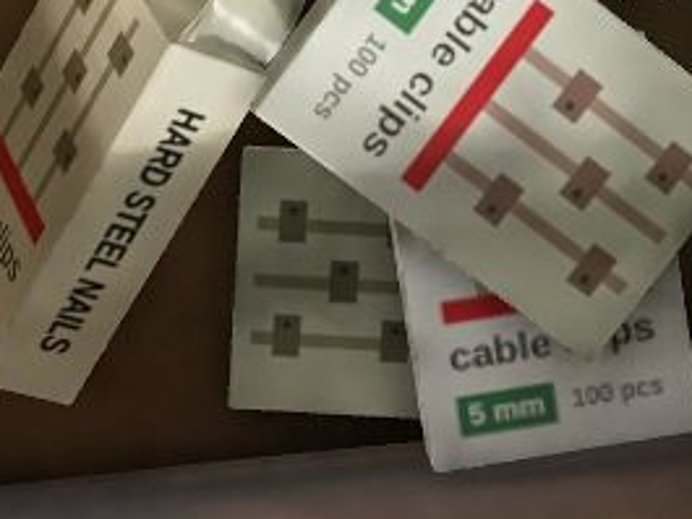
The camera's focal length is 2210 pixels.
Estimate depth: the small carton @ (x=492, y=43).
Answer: 465 mm
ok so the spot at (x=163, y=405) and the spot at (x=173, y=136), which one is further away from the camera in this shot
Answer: the spot at (x=163, y=405)
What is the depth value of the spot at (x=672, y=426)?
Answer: 506 mm
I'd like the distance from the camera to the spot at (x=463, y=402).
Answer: 504 mm
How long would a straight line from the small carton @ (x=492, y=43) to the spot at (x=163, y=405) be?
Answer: 142 mm
